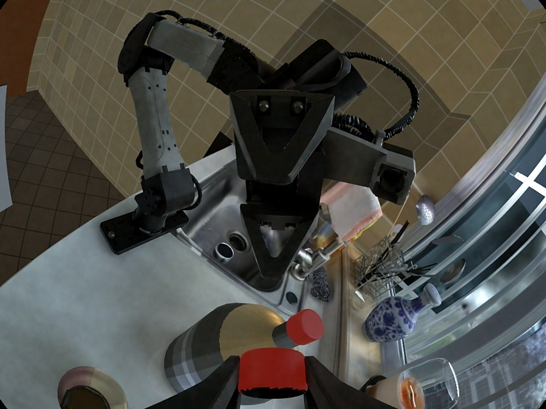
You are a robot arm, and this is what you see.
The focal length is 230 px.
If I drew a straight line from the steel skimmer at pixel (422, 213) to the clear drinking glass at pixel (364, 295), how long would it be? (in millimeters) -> about 368 mm
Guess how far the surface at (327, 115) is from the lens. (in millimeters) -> about 126 mm
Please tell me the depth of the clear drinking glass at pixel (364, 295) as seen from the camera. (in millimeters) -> about 558 mm
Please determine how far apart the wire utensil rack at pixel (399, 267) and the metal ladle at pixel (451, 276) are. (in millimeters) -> about 160 mm
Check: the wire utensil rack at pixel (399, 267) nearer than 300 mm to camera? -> no
